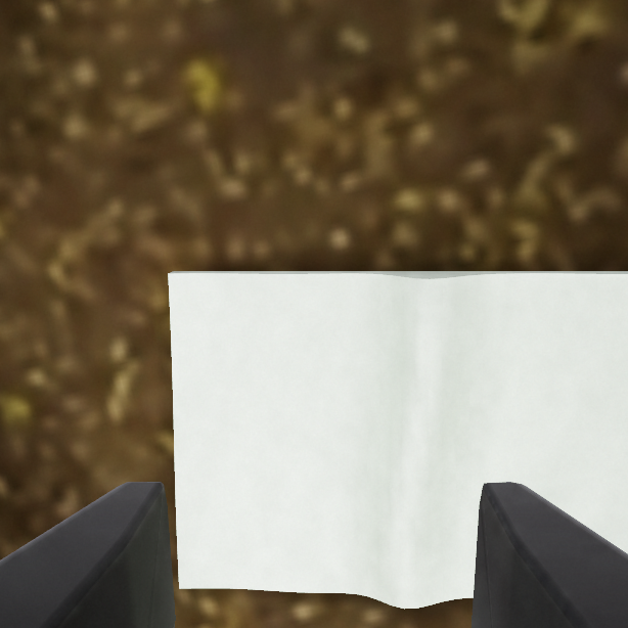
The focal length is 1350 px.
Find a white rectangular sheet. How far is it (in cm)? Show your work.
Location: (277, 383)
Opposite edges: (424, 271), (424, 606)
Size in the image = 606 - 271 = 335 px
Actual size ≈ 5.1 cm
Depth = focal length × actual size / size in the image = 1350 × 5.1 / 335 = 20.6 cm
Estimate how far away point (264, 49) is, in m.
0.200
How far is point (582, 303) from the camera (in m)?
0.198
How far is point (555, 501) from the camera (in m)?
0.205
